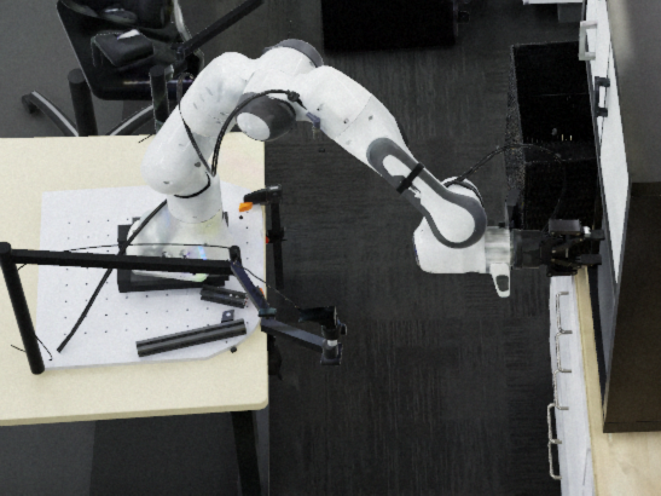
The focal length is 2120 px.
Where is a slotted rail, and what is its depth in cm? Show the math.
Pixel: (190, 339)
Opposite edges: (136, 349), (245, 326)
Apparent span = sqrt((245 - 136)**2 + (349 - 326)**2) = 111 px
Real span ~ 22.5 cm
Depth = focal length * real span / apparent span = 2120 * 22.5 / 111 = 429.7 cm
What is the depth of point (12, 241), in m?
4.53
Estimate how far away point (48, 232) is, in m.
4.52
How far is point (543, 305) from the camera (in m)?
5.36
